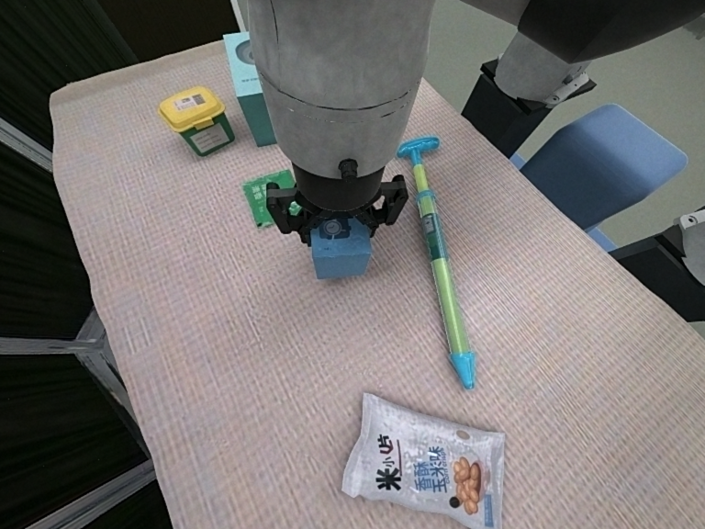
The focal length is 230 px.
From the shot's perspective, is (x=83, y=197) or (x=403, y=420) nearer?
(x=403, y=420)

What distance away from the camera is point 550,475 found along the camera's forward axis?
29.0cm

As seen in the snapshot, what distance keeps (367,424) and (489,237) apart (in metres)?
0.345

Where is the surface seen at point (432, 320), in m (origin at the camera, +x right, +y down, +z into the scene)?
(0.120, 0.084, 0.350)

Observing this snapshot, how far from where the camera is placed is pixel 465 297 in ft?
1.196

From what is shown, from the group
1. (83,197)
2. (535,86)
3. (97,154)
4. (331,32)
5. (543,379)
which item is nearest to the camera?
(331,32)

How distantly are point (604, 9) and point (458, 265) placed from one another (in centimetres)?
31.9

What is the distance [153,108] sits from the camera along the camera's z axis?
0.475 meters

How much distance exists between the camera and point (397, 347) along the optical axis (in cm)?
33.5

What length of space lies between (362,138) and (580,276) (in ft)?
1.509

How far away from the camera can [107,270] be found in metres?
0.357

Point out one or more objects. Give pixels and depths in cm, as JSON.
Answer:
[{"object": "green tub", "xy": [203, 134], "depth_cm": 40.6}, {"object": "white snack bag", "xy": [444, 455], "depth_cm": 26.7}, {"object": "green toy tube", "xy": [436, 238], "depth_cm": 36.5}]

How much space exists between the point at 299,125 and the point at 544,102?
0.657 m

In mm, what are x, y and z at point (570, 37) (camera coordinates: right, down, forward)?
(96, -100, 104)

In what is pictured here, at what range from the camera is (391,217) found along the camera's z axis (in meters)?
0.263

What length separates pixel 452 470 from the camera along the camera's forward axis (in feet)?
0.862

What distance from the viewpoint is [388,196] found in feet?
0.780
